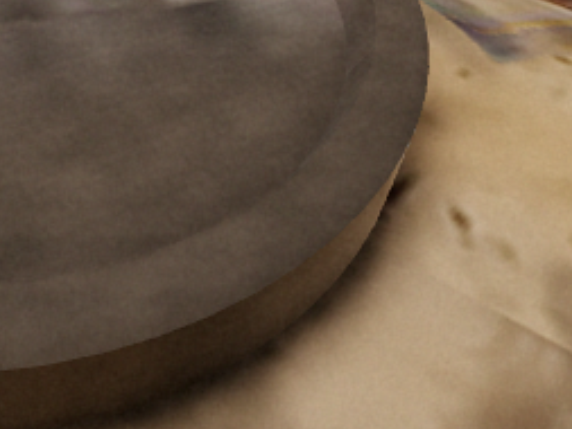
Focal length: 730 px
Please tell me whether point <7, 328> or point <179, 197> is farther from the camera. Point <179, 197>
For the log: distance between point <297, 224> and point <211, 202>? ~0.014m
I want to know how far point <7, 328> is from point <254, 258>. ~0.026m
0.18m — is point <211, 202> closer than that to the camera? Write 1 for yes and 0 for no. 1
